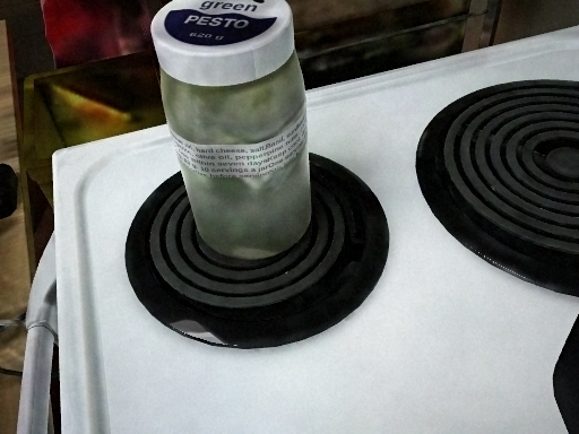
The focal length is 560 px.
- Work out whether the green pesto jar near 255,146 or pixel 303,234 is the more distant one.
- Pixel 303,234, by depth.
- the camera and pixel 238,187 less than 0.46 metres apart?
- Yes.
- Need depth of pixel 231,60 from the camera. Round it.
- Its depth is about 27 centimetres.
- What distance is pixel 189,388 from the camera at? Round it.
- That's 33 centimetres.
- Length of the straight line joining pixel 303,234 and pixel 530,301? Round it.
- I get 16 centimetres.
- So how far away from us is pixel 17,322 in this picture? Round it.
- That's 53 centimetres.
